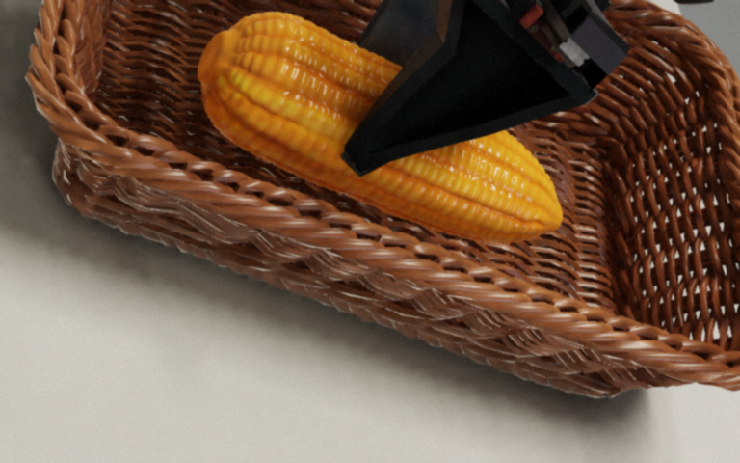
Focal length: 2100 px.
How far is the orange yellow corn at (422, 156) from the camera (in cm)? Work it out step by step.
Physical span ≈ 13.5 cm
Edge pixels: (204, 50), (560, 224)
Span in the image = √((560 − 204)² + (224 − 50)²) = 396 px
Depth = focal length × physical span ÷ span in the image = 2100 × 13.5 ÷ 396 = 71.6 cm
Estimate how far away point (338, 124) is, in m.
0.680
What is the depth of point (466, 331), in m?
0.742
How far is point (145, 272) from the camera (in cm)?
70.9
